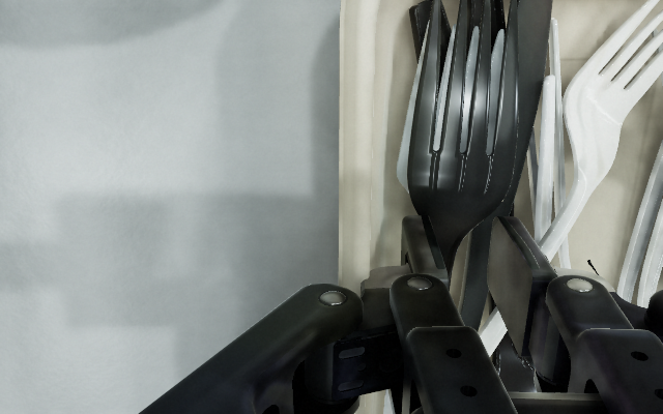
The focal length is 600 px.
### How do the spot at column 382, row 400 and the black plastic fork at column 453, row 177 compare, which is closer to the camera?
the black plastic fork at column 453, row 177

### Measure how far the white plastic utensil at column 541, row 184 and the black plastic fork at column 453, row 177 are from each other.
~3.2 centimetres

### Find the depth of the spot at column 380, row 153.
~15.6 centimetres

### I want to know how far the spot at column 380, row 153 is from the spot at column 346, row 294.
~4.8 centimetres

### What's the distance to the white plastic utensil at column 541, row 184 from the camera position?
~17.2 centimetres

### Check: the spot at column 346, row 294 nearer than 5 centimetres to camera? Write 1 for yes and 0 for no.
0

